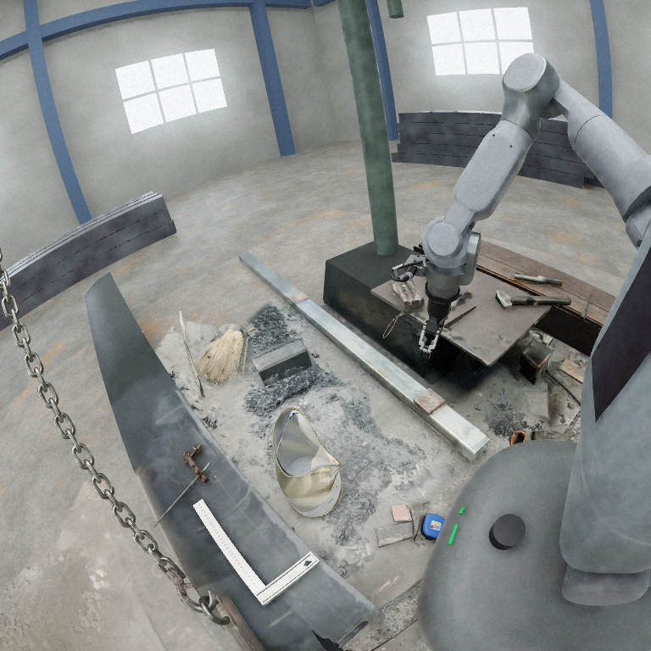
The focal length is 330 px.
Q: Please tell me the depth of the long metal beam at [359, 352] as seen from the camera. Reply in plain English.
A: Maybe 118.8 centimeters.
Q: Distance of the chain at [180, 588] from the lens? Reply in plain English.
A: The chain at [180, 588] sits about 36.4 centimeters away.
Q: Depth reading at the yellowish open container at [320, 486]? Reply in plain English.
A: Around 70.4 centimeters.
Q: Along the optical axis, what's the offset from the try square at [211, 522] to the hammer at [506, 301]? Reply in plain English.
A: It's 40.5 centimeters deeper.
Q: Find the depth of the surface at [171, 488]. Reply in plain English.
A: Roughly 61.4 centimeters from the viewpoint.
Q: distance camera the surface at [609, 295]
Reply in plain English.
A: It's 108.8 centimeters away.
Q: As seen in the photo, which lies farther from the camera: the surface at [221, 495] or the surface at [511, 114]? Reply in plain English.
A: I'd go with the surface at [221, 495].
